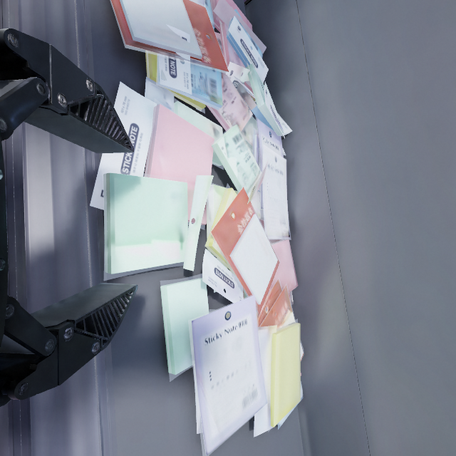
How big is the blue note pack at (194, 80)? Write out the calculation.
True size ~ 7.6 cm
Opposite edges: (156, 65), (222, 92)
Apparent size = sqrt((222 - 156)**2 + (92 - 65)**2) = 71 px
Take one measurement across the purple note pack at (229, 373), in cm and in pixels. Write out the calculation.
True size ~ 12.7 cm
Opposite edges: (222, 307), (236, 431)
Apparent size = sqrt((236 - 222)**2 + (431 - 307)**2) = 125 px
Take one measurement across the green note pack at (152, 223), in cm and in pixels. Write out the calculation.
True size ~ 8.3 cm
Opposite edges: (148, 270), (157, 175)
Apparent size = sqrt((157 - 148)**2 + (270 - 175)**2) = 95 px
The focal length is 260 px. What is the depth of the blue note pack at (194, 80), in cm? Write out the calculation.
Distance = focal length * true size / apparent size = 260 * 7.6 / 71 = 27.8 cm
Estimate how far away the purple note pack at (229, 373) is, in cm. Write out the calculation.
Distance = focal length * true size / apparent size = 260 * 12.7 / 125 = 26.4 cm
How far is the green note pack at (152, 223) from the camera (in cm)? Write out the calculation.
Distance = focal length * true size / apparent size = 260 * 8.3 / 95 = 22.7 cm
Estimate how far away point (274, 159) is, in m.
0.39
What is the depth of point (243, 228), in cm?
30.5
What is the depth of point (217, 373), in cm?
25.6
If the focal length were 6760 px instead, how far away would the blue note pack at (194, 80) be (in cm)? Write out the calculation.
Distance = focal length * true size / apparent size = 6760 * 7.6 / 71 = 723.6 cm
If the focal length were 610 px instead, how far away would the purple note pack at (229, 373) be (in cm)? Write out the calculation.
Distance = focal length * true size / apparent size = 610 * 12.7 / 125 = 62.0 cm
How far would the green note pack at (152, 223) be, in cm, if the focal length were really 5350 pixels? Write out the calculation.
Distance = focal length * true size / apparent size = 5350 * 8.3 / 95 = 467.4 cm
